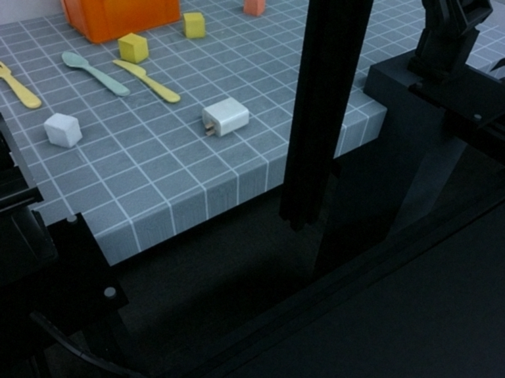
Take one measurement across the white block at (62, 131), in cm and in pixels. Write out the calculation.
Actual size: about 4.1 cm
Endpoints: (59, 145), (66, 115)
Size in the image = sqrt((66 - 59)^2 + (145 - 115)^2) = 31 px
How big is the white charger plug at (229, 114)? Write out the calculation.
Actual size: about 6.5 cm
Endpoints: (205, 125), (246, 108)
Size in the image = sqrt((246 - 205)^2 + (125 - 108)^2) = 44 px
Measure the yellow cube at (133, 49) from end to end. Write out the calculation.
Actual size: about 5.7 cm
Endpoints: (131, 32), (136, 63)
Size in the image = sqrt((136 - 131)^2 + (63 - 32)^2) = 31 px
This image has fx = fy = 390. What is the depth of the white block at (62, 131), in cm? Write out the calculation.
Distance = focal length * actual size / size in the image = 390 * 4.1 / 31 = 51.6 cm
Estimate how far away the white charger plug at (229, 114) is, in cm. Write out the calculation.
Distance = focal length * actual size / size in the image = 390 * 6.5 / 44 = 57.6 cm
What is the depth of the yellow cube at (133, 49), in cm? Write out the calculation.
Distance = focal length * actual size / size in the image = 390 * 5.7 / 31 = 71.7 cm
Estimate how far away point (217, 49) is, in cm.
73.0
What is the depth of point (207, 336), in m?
1.094
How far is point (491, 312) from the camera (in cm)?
36.1
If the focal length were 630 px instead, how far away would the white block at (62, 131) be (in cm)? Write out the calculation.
Distance = focal length * actual size / size in the image = 630 * 4.1 / 31 = 83.3 cm
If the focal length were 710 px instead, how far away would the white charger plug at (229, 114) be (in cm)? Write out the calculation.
Distance = focal length * actual size / size in the image = 710 * 6.5 / 44 = 104.9 cm
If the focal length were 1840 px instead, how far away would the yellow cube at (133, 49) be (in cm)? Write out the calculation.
Distance = focal length * actual size / size in the image = 1840 * 5.7 / 31 = 338.3 cm
